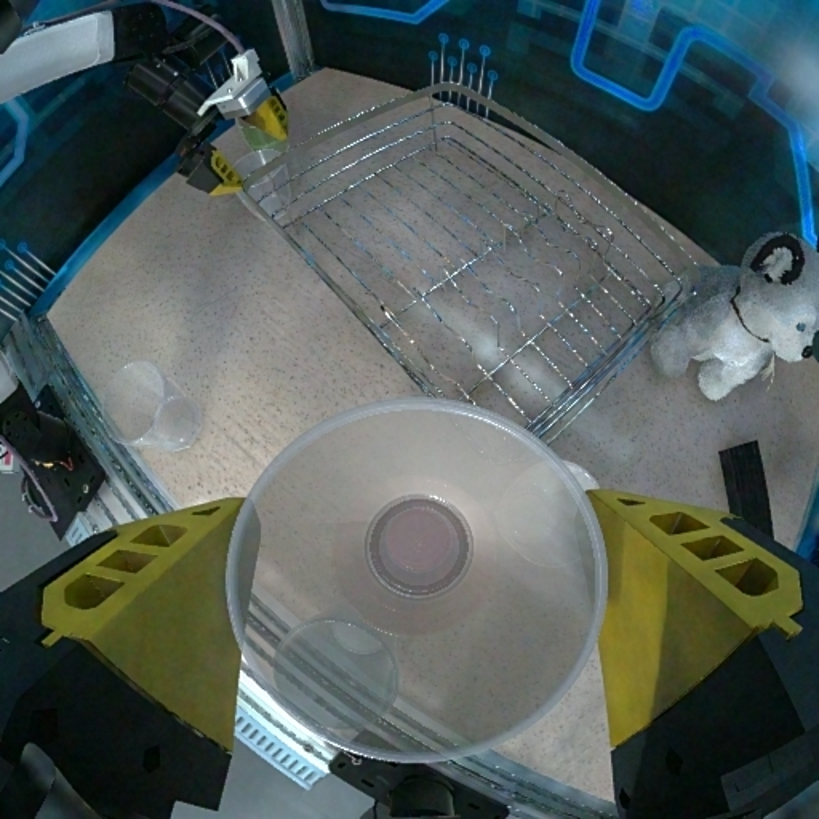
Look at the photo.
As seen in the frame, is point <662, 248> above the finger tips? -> Yes.
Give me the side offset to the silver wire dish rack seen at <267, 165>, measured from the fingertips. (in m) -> Should be 0.158 m to the left.
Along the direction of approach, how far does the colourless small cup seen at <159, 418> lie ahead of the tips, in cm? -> 19.5 cm from the fingertips.
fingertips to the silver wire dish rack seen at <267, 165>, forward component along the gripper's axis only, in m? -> The silver wire dish rack seen at <267, 165> is 0.377 m ahead.
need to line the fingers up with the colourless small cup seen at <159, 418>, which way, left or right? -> The colourless small cup seen at <159, 418>? left.
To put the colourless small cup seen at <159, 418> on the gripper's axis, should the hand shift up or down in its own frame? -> To aim directly at the colourless small cup seen at <159, 418>, the end effector must shift, in its own frame, down.
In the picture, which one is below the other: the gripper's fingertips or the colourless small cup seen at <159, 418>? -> In the picture, the gripper's fingertips are below the colourless small cup seen at <159, 418>.
